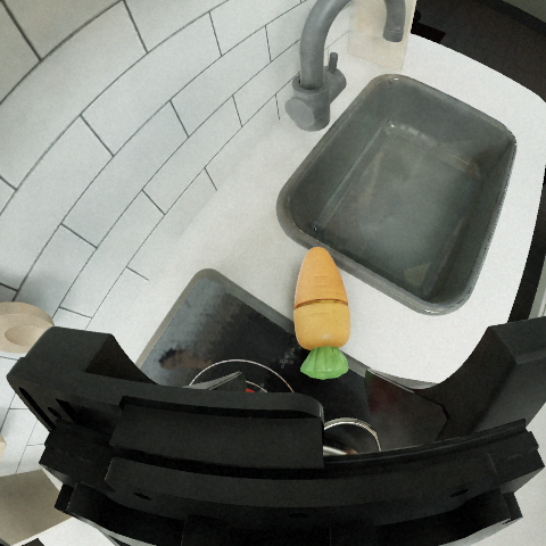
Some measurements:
(1) Depth of the orange carrot at <320, 264> from the viewer?
A: 0.205 meters
B: 0.313 meters
C: 0.479 meters
D: 0.733 meters
Solution: A
(2) How far away does the spot at pixel <216, 102> sit from the point where this was shot?
A: 0.432 meters
B: 0.200 meters
C: 0.043 meters
D: 0.093 meters
Solution: B
(3) What is the distance between the camera and the spot at pixel <228, 195>?
A: 0.266 meters
B: 0.160 meters
Solution: A
(4) Based on this photo, what's the distance between the spot at pixel <340, 339> and the orange carrot at <320, 264>?
A: 0.052 meters
B: 0.015 meters
C: 0.028 meters
D: 0.095 meters
Solution: A
(5) closer one? the spot at pixel <340, 339> / the spot at pixel <77, 101>
A: the spot at pixel <340, 339>
B: the spot at pixel <77, 101>
Solution: B
(6) How far is the spot at pixel <216, 102> from the spot at pixel <49, 98>?
A: 0.126 meters
B: 0.189 meters
C: 0.285 meters
Solution: A
